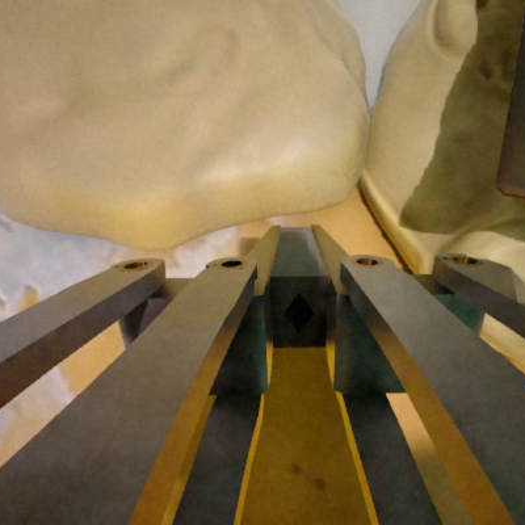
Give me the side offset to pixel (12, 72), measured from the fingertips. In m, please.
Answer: Left 0.132 metres.
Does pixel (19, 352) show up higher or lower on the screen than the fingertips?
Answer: Lower.
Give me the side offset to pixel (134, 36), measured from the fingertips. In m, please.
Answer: Left 0.077 metres.
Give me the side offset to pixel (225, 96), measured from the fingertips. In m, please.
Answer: Left 0.033 metres.
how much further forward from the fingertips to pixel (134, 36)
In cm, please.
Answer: Approx. 3.7 centimetres.
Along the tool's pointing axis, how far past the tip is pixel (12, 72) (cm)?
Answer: Approx. 2.8 centimetres.
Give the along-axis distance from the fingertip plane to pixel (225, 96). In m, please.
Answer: Approx. 0.022 metres.
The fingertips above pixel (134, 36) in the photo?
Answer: No.
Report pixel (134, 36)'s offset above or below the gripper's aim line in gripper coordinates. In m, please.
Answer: Up 0.095 metres.
